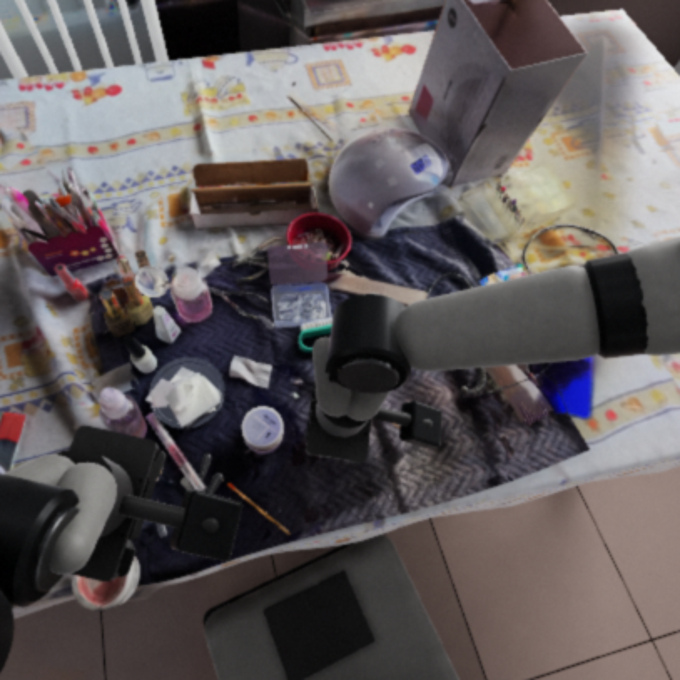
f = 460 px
I need the length of the open long cardboard box @ <208, 214>. Use inches. Round it. -> 8 inches
Work out how far the open long cardboard box @ <208, 214> is from the camera's viewpoint. Use inches. Round it. -> 29 inches
Not the pixel distance, the real one: how far is the translucent rounded dome @ <396, 174> from the open long cardboard box @ <208, 214>? Use inches. Round it. -> 12 inches
